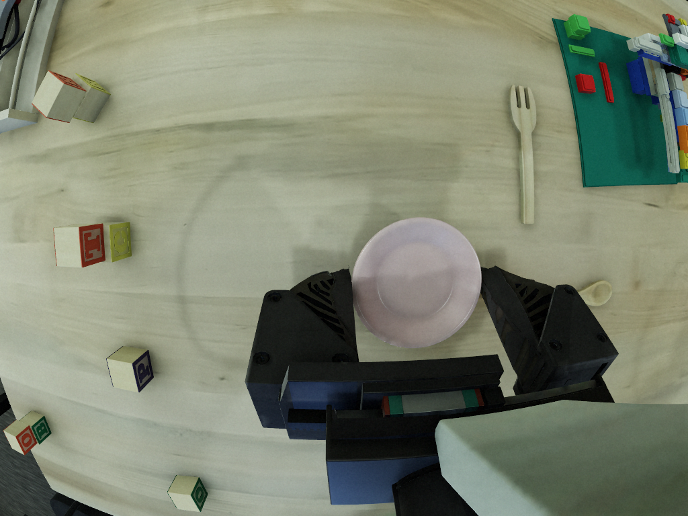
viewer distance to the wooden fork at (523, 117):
23cm
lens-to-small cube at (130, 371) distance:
23cm
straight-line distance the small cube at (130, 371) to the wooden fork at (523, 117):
38cm
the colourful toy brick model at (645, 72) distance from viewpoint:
20cm
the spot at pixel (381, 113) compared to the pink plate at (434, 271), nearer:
the pink plate at (434, 271)
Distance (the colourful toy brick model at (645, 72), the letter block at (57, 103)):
50cm
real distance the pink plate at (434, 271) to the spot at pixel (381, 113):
12cm
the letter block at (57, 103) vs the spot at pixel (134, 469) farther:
the spot at pixel (134, 469)
